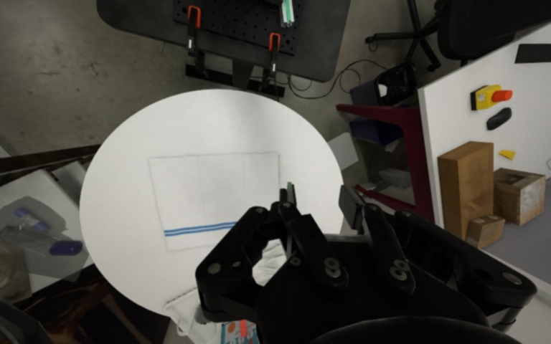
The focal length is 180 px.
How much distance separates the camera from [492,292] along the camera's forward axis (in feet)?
0.235

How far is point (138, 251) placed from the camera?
62.6 centimetres

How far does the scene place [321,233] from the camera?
3.64 inches

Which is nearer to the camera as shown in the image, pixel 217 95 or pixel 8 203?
pixel 217 95

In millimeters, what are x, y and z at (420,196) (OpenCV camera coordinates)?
(774, 129, 983)

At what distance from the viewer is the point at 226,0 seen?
0.451 metres

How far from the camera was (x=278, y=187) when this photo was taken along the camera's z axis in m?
0.670

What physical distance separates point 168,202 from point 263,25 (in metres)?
0.592

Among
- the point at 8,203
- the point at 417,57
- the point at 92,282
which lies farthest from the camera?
the point at 417,57

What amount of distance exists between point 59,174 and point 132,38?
31.43 inches

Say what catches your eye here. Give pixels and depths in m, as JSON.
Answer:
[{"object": "long cardboard box", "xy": [465, 203], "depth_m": 0.797}, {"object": "clear bottle", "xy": [45, 246], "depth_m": 0.625}, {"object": "stop button", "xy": [484, 101], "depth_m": 0.720}]

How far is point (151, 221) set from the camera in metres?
0.610

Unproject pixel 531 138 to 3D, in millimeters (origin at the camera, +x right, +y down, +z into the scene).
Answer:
(1253, -163, 897)

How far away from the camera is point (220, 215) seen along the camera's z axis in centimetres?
65.2

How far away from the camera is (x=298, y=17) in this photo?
19.43 inches

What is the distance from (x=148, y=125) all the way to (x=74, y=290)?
2.561ft

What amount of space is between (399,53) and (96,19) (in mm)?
1906

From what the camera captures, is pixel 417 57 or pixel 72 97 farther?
pixel 417 57
